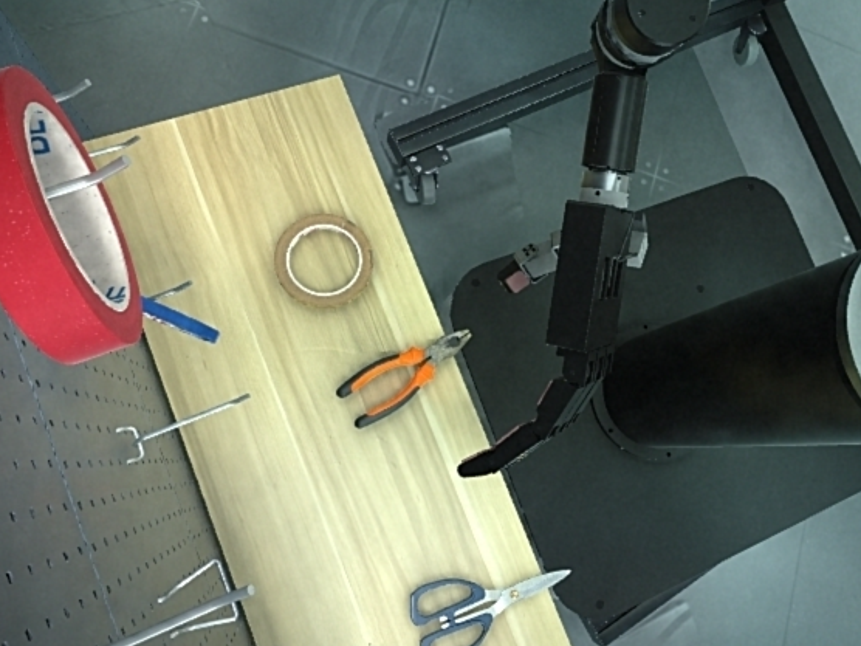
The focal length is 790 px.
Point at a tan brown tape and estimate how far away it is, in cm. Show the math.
Position in the image: (282, 271)
Edge pixels: (274, 261), (373, 261)
Apparent size = 373 - 274 = 99 px
Actual size ≈ 10.7 cm
Depth = focal length · actual size / apparent size = 790 · 10.7 / 99 = 85.4 cm
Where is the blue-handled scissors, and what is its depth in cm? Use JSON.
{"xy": [448, 628], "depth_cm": 84.2}
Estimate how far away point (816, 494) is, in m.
1.215
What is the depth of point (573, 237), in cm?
69.6
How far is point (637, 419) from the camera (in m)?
1.059
